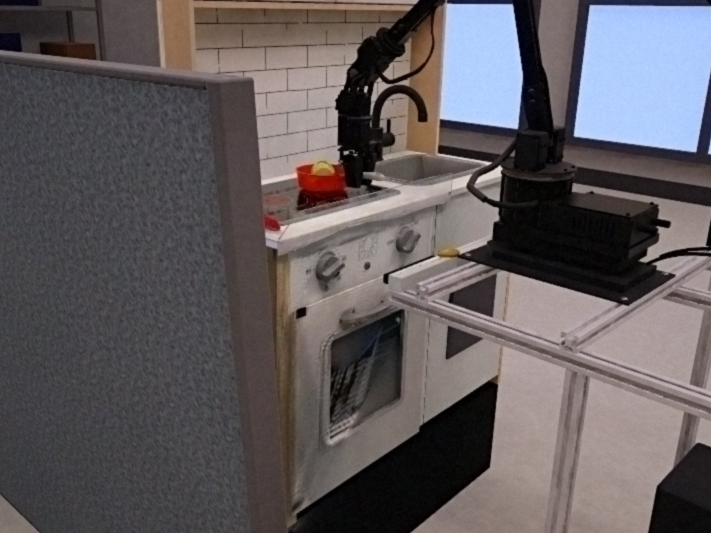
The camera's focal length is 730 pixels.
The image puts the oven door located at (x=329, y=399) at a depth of 110.9 centimetres.
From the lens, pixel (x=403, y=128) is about 154.5 centimetres away.
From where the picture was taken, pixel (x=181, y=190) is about 71.9 centimetres away.
